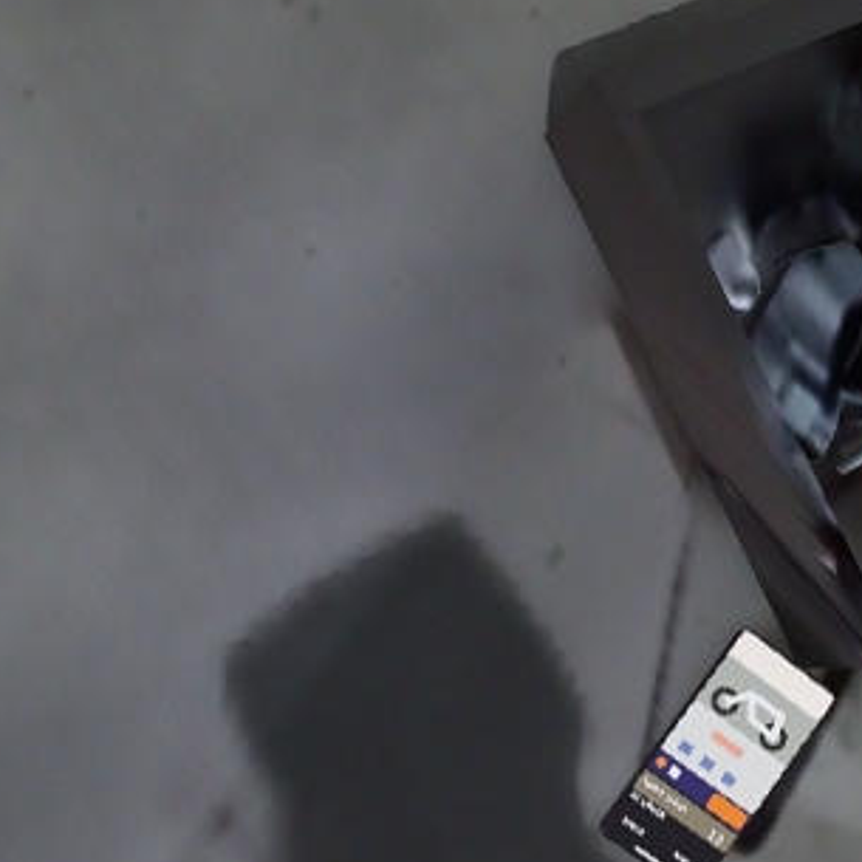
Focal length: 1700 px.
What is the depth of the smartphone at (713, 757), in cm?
92.7
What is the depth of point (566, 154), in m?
0.954
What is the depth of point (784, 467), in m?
0.855
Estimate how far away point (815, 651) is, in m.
0.917
